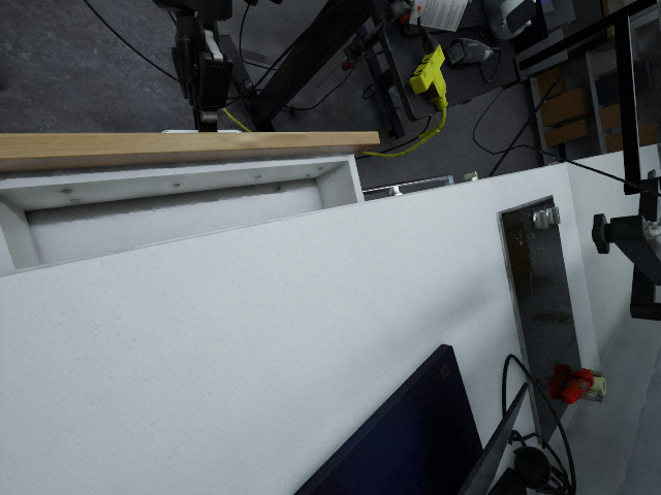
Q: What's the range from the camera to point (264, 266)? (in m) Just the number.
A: 0.273
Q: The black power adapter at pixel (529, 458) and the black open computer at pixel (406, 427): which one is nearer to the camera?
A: black open computer
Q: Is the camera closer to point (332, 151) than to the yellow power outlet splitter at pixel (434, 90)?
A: Yes
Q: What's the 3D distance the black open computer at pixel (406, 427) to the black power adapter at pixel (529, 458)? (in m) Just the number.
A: 0.324
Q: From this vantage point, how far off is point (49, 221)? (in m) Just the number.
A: 0.306
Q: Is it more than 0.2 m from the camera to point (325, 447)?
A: Yes
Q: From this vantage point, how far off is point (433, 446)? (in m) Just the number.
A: 0.369
